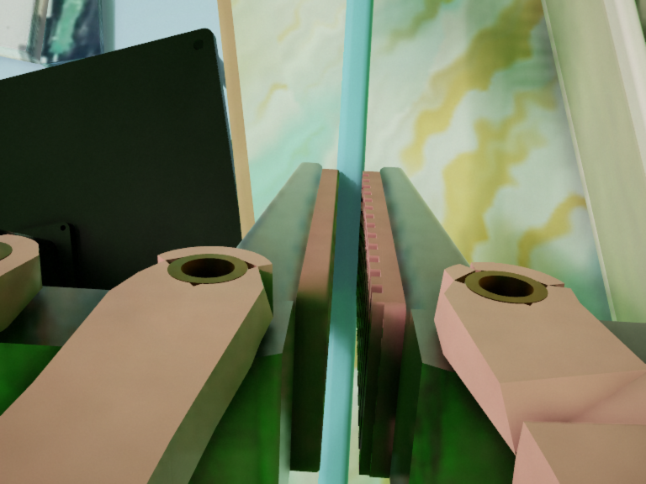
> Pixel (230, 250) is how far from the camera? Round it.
5 centimetres.
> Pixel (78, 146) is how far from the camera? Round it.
72 centimetres.
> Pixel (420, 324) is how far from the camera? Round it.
5 centimetres.
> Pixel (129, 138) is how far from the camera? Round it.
71 centimetres.
